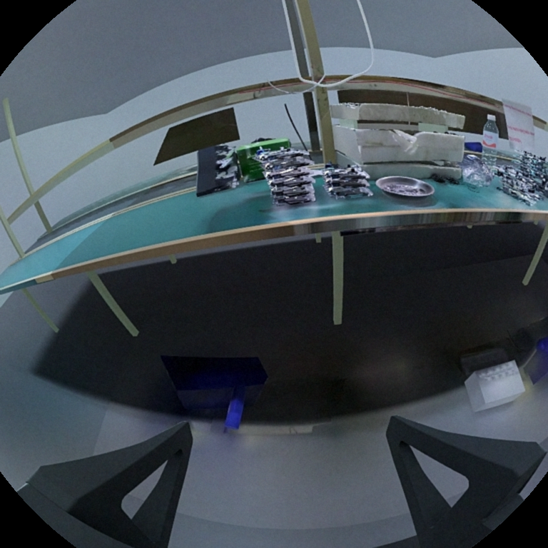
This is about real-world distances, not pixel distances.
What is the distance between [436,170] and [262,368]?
0.816m

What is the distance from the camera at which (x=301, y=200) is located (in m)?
0.449

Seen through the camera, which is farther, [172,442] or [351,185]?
[351,185]

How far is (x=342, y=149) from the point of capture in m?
0.594

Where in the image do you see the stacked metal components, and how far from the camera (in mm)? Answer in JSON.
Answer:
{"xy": [356, 172], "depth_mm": 437}

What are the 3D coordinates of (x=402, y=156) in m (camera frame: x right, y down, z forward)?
(0.327, -0.298, 0.476)

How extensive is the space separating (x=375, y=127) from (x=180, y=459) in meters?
0.858

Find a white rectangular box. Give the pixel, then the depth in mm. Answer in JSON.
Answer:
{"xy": [481, 395], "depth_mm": 542}

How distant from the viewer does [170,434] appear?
72 mm

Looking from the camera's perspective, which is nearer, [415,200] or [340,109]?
[415,200]

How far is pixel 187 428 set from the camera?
0.288 feet

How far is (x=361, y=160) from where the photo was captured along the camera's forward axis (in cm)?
49.7

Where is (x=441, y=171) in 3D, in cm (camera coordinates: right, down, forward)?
(46.1, -28.2, 48.1)

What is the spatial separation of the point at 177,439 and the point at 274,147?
0.670 m

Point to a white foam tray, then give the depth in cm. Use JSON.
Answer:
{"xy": [398, 139], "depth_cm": 44.8}

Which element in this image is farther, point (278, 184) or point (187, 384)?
point (187, 384)

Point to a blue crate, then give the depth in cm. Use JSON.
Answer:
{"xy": [249, 379], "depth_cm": 71.9}

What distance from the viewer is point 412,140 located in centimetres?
42.4

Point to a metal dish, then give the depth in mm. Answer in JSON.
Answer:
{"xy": [406, 198], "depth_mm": 388}

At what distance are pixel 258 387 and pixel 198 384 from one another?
0.217m

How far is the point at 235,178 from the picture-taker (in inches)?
24.91

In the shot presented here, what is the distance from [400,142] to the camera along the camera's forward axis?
1.482ft
